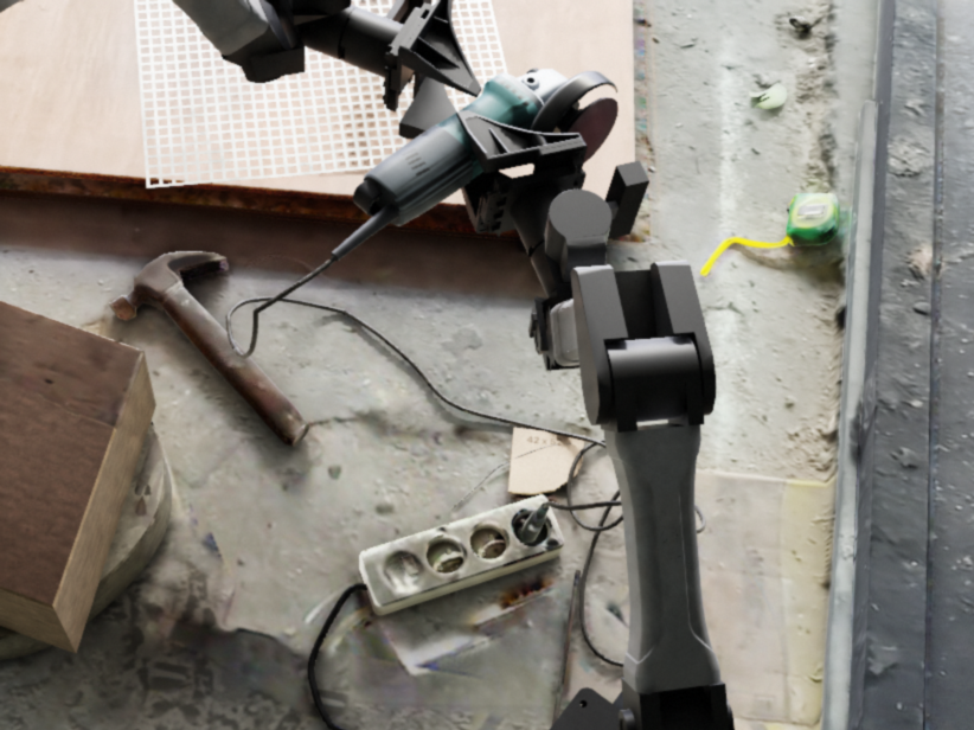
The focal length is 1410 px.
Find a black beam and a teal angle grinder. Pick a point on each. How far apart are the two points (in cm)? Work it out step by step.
Black beam: at (896, 698), depth: about 132.5 cm
Teal angle grinder: at (433, 168), depth: about 133.4 cm
Difference across the image: about 66.4 cm
Depth difference = 133.4 - 132.5 = 0.9 cm
Straight-line distance = sqrt(difference across the image^2 + depth difference^2) = sqrt(66.4^2 + 0.9^2) = 66.4 cm
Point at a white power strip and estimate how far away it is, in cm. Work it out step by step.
Pixel: (418, 557)
Edges: (366, 585), (556, 522)
Apparent size = sqrt((556 - 366)^2 + (585 - 522)^2) = 200 px
True size: about 20.0 cm
Distance from the camera = focal length * true size / apparent size = 1410 * 20.0 / 200 = 141.0 cm
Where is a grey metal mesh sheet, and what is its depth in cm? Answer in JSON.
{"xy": [153, 81], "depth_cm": 161.1}
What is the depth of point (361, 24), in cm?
141.1
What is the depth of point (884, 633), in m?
1.355
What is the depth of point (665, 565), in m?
1.038
